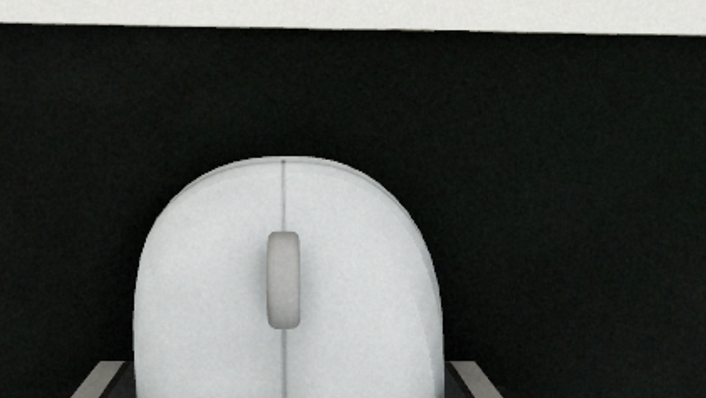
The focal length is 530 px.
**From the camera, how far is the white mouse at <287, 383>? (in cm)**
About 9.4 cm from the camera.

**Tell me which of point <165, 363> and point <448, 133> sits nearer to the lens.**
That would be point <165, 363>.

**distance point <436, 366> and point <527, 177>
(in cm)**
I'd say 4.7 cm.

